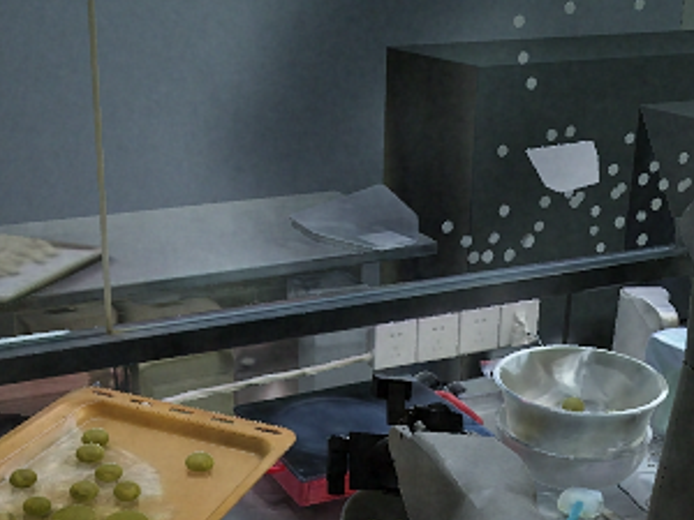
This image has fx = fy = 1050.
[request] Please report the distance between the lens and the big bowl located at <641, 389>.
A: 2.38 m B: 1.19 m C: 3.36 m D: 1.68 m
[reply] D
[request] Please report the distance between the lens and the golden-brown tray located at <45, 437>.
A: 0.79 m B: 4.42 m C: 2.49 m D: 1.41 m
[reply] D
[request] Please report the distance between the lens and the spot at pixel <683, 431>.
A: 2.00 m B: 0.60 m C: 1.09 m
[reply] B
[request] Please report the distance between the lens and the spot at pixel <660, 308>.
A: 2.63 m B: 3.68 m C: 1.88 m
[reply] C
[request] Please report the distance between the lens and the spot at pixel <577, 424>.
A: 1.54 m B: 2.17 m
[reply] A
